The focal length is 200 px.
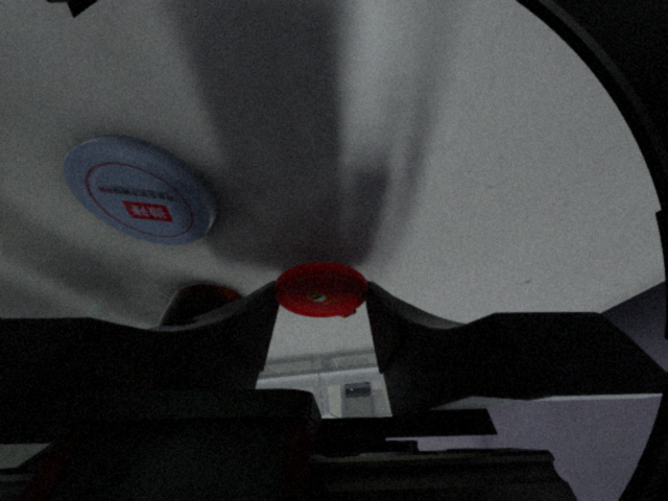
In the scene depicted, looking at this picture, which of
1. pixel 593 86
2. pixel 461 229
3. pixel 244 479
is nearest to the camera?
pixel 244 479

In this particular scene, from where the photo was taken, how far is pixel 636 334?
11.03 inches

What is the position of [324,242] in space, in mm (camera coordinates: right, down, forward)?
(-7, -6, 147)

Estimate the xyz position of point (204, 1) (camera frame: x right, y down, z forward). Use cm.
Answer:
(-4.3, -8.2, 6.4)

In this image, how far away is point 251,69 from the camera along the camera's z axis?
0.251 ft

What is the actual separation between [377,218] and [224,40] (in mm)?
108

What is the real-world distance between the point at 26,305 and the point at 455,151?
375mm

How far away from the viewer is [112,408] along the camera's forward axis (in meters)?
0.026

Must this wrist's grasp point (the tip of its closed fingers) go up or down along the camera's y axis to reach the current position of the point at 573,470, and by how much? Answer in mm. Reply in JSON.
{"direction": "down", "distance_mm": 381}

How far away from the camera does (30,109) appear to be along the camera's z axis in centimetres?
8.1

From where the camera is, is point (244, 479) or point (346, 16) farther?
point (346, 16)

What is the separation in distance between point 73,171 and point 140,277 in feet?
0.337

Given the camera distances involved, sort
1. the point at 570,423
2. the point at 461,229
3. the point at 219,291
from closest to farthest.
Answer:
1. the point at 461,229
2. the point at 219,291
3. the point at 570,423

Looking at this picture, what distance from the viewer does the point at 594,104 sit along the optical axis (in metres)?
0.092

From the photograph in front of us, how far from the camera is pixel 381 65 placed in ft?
0.256

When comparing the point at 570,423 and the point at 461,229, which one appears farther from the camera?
the point at 570,423

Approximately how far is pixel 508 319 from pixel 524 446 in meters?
0.735

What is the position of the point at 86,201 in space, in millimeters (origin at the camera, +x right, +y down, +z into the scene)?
(-127, -25, 100)

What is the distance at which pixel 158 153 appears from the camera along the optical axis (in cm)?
9.2

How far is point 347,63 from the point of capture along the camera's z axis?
0.252 ft

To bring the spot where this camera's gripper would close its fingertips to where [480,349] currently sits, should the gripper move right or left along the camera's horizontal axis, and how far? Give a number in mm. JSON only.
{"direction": "right", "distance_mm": 38}

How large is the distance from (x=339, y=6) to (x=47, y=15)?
9.7 centimetres

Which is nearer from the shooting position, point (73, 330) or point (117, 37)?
point (73, 330)

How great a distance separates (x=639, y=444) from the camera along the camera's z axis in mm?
278

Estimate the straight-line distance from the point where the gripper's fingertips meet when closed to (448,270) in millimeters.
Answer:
122

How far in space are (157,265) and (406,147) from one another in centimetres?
19.6

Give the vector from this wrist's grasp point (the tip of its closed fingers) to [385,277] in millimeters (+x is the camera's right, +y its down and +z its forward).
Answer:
(57, 4, 40)
